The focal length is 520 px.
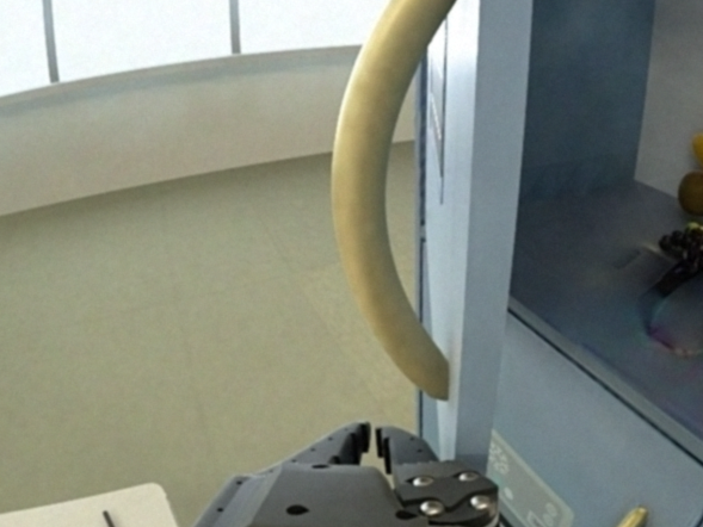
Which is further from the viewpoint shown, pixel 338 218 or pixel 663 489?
pixel 663 489

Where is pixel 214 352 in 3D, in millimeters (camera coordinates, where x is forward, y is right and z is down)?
(1766, -479, 307)

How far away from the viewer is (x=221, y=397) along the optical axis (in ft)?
5.133

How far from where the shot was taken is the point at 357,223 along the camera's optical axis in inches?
4.66

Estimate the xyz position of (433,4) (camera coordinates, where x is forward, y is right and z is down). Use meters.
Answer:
(0.094, 0.015, -0.051)

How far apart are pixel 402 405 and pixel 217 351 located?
67.9 cm

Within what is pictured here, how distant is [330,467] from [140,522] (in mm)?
337

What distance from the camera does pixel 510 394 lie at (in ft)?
1.015

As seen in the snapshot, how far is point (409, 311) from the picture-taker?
13.2 cm

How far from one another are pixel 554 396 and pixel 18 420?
1.755 metres

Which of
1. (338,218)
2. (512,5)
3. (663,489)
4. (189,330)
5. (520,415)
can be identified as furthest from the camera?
(189,330)

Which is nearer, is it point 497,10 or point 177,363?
point 497,10

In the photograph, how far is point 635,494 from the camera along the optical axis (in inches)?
8.54

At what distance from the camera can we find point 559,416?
10.47 inches

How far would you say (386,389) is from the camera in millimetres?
1563

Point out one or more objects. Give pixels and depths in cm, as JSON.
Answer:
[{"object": "black grapes", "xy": [694, 239], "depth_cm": 28.3}, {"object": "brown toy food", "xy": [691, 199], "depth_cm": 35.0}, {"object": "cabinet door", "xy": [474, 5], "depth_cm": 7.9}]

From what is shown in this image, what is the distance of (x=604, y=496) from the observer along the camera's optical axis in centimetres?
24.1

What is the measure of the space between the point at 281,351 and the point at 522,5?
1.740 m
